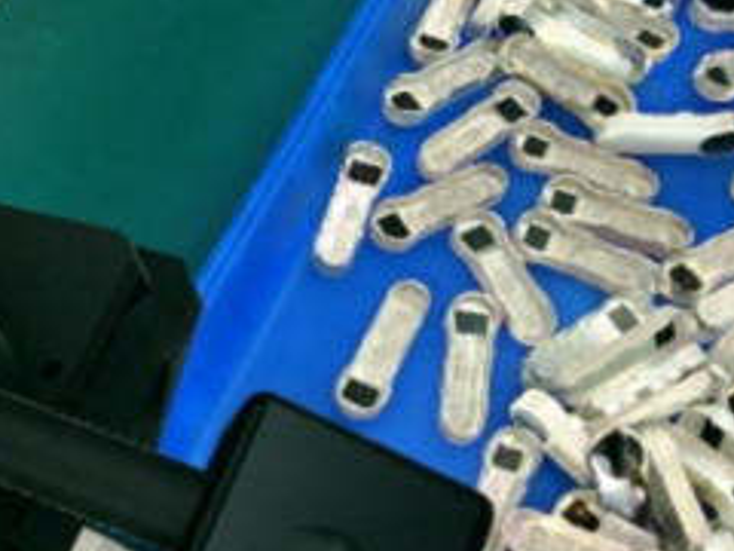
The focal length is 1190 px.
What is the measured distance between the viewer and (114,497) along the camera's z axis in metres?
0.171

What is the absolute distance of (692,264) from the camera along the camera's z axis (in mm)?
466

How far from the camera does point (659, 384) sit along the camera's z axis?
0.425 m

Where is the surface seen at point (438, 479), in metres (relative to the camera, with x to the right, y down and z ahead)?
(0.010, 0.031, 0.181)

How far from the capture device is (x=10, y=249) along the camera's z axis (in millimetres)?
224

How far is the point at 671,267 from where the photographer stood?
46.4 cm

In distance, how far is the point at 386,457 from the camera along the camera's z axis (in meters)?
0.179

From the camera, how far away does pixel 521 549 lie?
0.397m

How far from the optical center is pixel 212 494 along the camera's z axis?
0.170 meters

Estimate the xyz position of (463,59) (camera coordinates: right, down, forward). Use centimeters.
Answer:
(3.4, -8.3, 49.2)

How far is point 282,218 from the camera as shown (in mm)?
432
